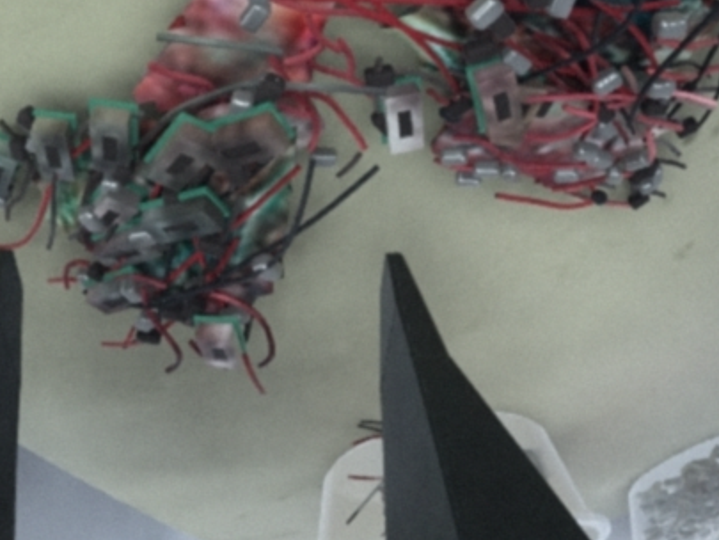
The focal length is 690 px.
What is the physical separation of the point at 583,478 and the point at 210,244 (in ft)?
1.078

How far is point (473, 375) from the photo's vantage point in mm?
252

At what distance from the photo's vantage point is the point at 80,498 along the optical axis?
514 mm

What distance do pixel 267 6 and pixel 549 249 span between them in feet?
0.391

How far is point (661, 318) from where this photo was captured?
24.7 centimetres

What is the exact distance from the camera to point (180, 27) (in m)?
0.117

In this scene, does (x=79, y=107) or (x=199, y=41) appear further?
(x=79, y=107)

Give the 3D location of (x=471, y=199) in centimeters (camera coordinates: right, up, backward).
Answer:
(2.9, 1.8, -17.5)

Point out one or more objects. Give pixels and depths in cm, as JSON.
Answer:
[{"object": "clear container", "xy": [718, 471], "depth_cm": 36.3}]

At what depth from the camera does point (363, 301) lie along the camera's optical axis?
0.202m

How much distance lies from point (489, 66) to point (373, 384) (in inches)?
5.75

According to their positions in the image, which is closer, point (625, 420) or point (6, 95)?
point (6, 95)

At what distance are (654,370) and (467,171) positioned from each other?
0.584 ft

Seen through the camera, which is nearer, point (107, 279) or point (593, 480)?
point (107, 279)

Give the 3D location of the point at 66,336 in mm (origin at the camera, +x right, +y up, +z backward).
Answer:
(-88, -22, -195)

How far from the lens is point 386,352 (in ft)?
0.423

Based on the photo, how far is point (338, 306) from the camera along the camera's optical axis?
0.665 feet

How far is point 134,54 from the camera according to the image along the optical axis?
12.5 cm
